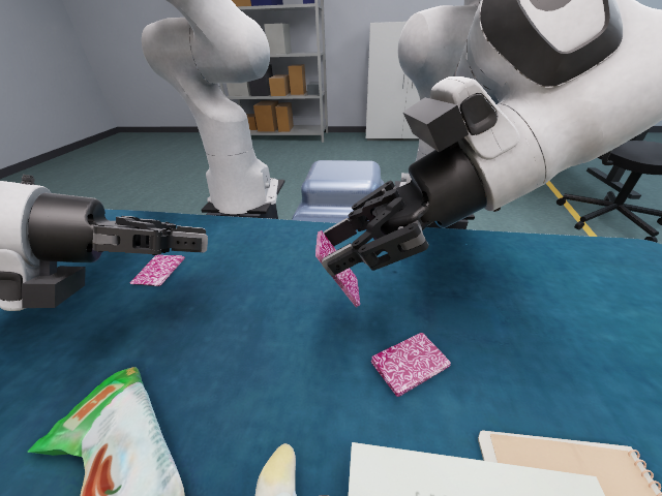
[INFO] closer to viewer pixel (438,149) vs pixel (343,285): Pixel (438,149)
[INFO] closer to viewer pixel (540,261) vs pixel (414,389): Pixel (414,389)
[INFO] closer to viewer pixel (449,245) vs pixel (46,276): Pixel (46,276)
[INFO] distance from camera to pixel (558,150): 24.4 cm
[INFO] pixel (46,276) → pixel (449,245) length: 62.4 cm
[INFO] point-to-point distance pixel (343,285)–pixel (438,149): 16.9 cm
